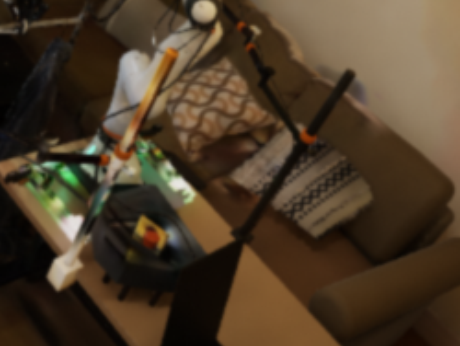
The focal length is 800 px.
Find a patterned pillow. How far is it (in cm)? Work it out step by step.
Location: (223, 111)
Edge pixels: (173, 124), (251, 88)
Apparent span = √((251 − 173)² + (124 − 88)²) = 86 px
Physical span ≈ 38.8 cm
Depth = focal length × physical span / apparent span = 800 × 38.8 / 86 = 360.9 cm
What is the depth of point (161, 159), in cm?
268.7
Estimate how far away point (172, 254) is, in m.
2.244
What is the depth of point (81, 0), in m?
3.970
